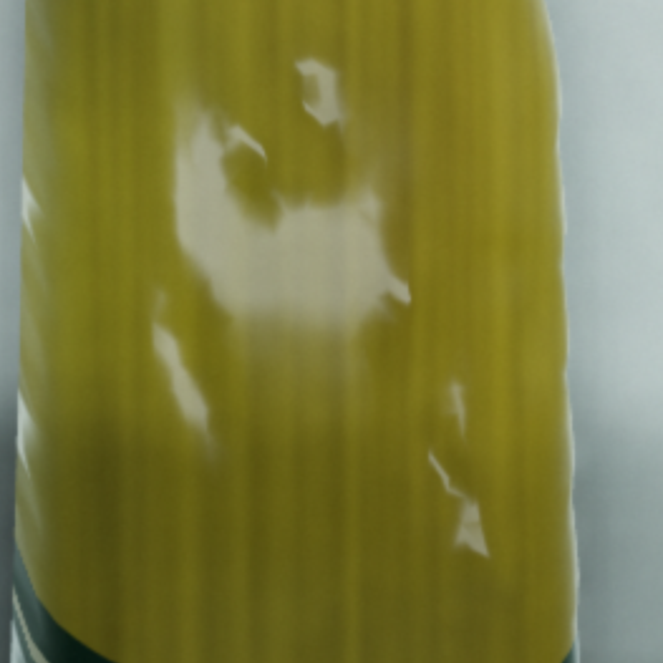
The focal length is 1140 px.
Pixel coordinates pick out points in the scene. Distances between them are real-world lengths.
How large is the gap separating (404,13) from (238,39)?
0.023 metres

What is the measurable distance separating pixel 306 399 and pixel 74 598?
0.041 m

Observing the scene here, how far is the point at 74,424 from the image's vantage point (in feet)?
0.515

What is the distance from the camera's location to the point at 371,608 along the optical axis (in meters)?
0.156

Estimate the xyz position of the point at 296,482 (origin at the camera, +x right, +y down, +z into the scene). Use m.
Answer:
(-0.005, 0.019, 0.154)

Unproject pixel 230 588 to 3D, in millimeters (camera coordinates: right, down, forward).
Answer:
(-13, 33, 154)

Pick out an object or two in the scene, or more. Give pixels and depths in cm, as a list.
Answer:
- yellow spaghetti package [278, 255]: 15.3 cm

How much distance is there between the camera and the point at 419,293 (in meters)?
0.155

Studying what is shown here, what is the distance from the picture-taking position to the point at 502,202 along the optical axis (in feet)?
0.520

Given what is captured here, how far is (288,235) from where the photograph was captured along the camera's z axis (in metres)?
0.153

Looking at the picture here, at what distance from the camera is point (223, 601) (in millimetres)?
153

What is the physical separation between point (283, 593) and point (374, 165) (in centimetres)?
5.7

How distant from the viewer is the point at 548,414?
6.43 inches

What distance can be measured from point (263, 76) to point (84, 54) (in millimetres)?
26

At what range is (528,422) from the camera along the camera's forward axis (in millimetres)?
161
